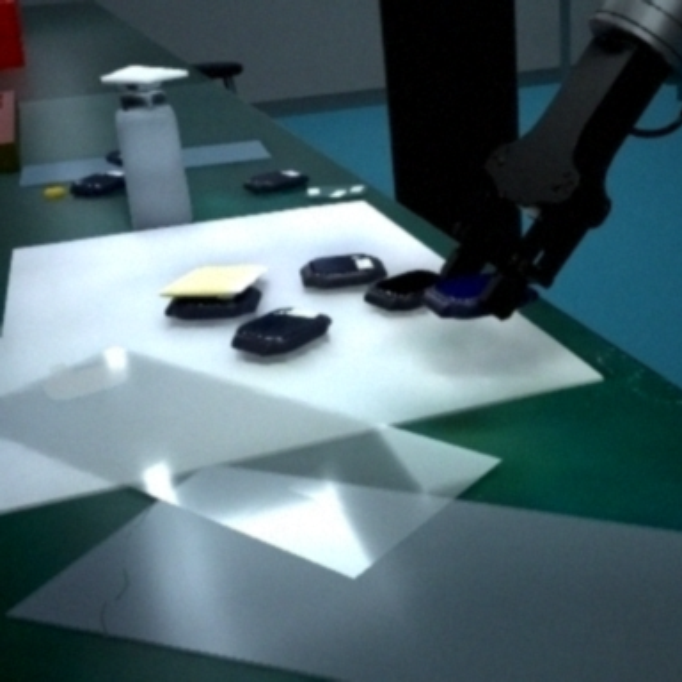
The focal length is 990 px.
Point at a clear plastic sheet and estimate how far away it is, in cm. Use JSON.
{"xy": [309, 475], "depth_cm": 43.4}
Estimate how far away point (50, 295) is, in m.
0.683
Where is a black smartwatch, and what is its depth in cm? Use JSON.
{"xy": [455, 302], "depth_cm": 49.8}
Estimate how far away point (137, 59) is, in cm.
204.8
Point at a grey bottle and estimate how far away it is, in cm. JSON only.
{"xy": [166, 206], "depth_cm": 82.8}
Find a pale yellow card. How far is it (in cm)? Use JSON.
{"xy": [215, 276], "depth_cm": 64.7}
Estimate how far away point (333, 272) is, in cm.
65.4
